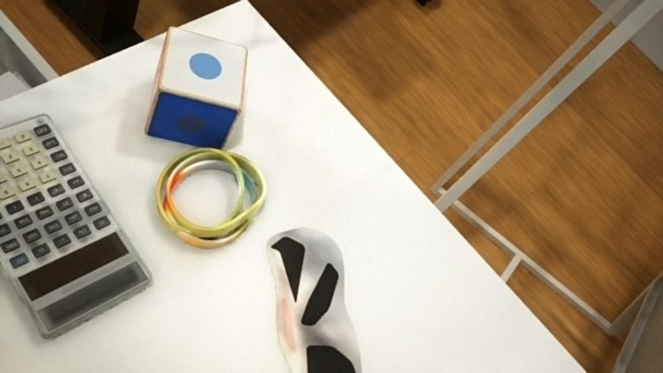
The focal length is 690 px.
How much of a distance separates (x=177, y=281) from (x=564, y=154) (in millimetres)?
1556

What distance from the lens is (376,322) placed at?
48.0 cm

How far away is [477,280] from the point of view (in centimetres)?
53.2

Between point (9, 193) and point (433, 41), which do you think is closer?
point (9, 193)

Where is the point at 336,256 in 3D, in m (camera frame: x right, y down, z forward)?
(0.003, 0.050, 0.490)

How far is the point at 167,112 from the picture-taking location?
0.457m

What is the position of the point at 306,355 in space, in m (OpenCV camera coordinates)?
(-0.016, 0.109, 0.445)

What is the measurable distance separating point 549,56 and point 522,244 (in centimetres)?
68.1

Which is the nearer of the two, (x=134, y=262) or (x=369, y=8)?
(x=134, y=262)

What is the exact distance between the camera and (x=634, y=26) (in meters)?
0.661

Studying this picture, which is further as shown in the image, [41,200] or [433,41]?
[433,41]

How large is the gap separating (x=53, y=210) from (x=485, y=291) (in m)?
0.315

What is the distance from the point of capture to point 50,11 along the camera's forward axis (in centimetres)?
141.6

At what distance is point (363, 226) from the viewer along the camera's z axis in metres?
0.515

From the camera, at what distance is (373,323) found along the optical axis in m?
0.478

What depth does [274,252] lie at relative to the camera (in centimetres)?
47.3

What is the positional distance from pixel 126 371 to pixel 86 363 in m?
0.023
